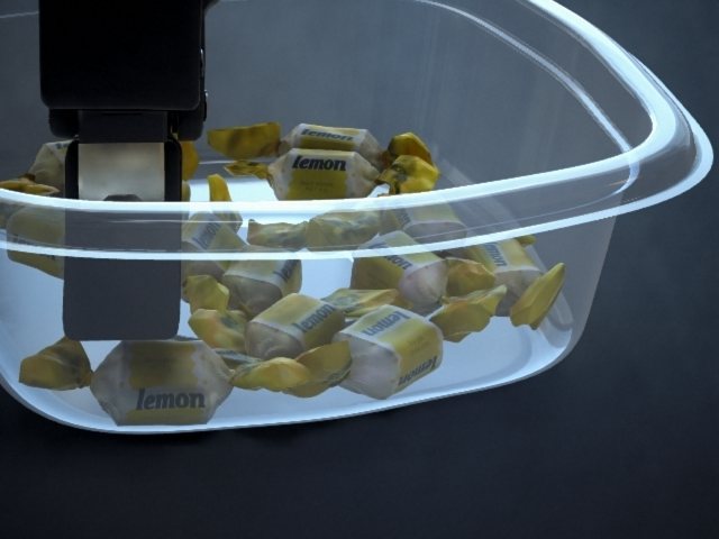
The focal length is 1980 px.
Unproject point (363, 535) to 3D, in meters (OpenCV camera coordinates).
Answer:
(0.001, 0.048, 0.360)

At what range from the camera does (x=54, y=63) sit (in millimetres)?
335

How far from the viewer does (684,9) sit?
639 mm

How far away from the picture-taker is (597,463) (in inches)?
15.21

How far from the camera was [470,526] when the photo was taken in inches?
14.34

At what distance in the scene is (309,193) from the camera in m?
0.472

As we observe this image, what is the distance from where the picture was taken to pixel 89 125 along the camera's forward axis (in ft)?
1.156

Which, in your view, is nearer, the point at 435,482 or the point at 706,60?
the point at 435,482

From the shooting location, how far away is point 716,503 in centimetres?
37.6

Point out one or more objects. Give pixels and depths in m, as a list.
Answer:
- sweet (297, 171): 0.470 m

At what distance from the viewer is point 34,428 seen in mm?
387

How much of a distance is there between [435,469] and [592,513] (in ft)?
0.104

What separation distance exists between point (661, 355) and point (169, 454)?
4.45 inches

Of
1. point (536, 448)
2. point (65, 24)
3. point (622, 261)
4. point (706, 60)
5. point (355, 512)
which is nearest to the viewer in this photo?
point (65, 24)

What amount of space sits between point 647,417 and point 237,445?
0.277 feet

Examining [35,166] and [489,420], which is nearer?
[489,420]

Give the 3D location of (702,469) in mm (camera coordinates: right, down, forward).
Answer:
(67, 39, 386)

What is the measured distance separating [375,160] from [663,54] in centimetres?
14.6
